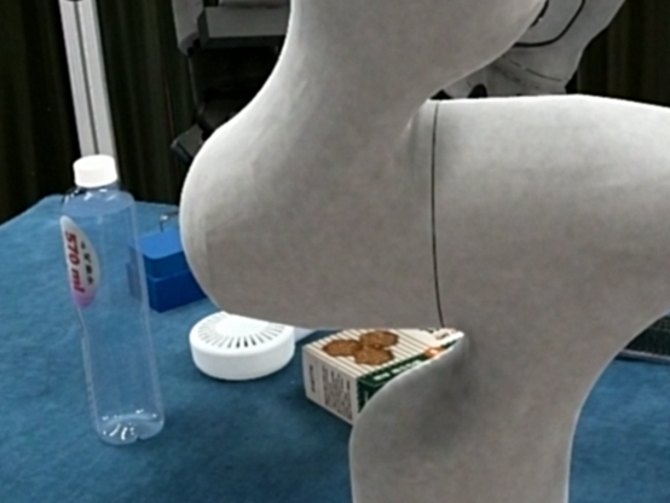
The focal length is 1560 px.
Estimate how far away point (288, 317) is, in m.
0.747
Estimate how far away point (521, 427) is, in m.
0.735
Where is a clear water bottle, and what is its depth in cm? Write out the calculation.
Location: (117, 369)
Edge pixels: (76, 317), (148, 307)
Size in pixels = sqrt((148 - 76)^2 + (317 - 307)^2) = 73 px
Physical size: about 5.8 cm
Depth = focal length * physical size / size in pixels = 1560 * 5.8 / 73 = 123.9 cm
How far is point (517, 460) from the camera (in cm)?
74.5
